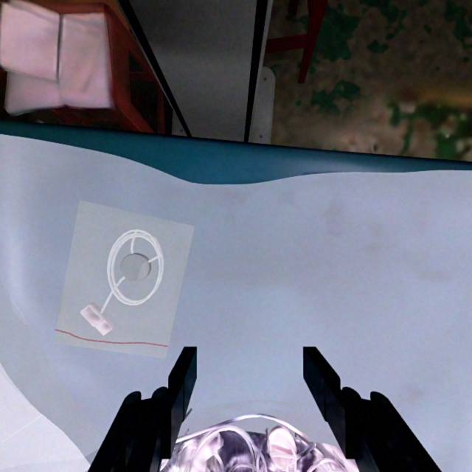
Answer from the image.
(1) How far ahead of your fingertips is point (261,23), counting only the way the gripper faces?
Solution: approximately 5.4 inches
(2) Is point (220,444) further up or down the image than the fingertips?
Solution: down
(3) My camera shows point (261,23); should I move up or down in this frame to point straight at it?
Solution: up
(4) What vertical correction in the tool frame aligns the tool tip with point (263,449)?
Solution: down by 5.4 inches
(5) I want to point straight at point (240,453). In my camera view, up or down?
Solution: down
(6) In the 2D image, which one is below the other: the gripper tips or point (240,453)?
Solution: point (240,453)
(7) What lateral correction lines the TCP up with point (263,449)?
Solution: right by 0.8 inches
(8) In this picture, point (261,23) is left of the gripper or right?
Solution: right
